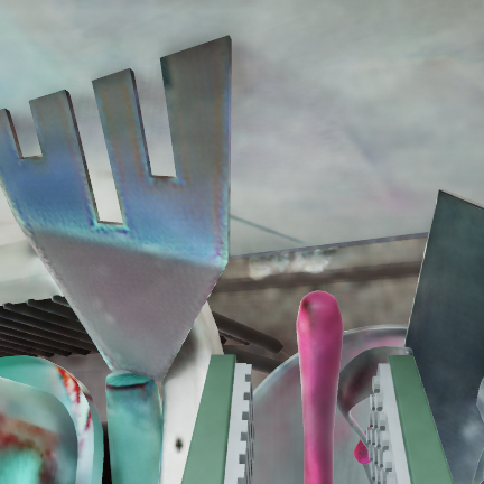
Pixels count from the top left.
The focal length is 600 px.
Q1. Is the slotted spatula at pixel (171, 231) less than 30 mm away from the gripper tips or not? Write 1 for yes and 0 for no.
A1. 0

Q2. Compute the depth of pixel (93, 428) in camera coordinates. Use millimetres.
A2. 161

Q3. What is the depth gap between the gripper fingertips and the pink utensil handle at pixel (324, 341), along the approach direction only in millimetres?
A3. 13

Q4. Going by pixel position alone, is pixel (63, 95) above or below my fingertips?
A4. above

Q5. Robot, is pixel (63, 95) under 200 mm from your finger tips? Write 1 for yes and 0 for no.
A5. 1

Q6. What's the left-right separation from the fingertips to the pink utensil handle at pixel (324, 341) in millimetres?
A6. 3 right

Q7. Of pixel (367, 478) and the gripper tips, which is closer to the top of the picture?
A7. the gripper tips

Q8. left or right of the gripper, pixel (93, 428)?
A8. left

